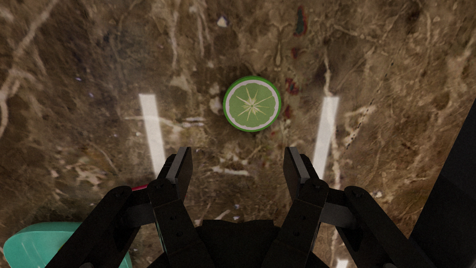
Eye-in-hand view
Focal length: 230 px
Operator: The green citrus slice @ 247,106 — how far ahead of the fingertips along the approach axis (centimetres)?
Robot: 4.8 centimetres
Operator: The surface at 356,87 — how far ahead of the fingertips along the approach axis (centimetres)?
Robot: 5.8 centimetres
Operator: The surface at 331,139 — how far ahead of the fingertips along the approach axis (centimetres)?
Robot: 5.9 centimetres
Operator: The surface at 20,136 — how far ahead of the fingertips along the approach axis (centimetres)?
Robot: 5.1 centimetres
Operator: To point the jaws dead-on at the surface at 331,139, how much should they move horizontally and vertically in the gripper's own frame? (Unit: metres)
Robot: right: 0.091 metres; down: 0.017 metres
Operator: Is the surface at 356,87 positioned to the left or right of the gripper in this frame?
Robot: right
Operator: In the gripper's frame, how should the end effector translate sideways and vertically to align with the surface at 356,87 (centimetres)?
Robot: right: 10.3 centimetres; up: 3.5 centimetres
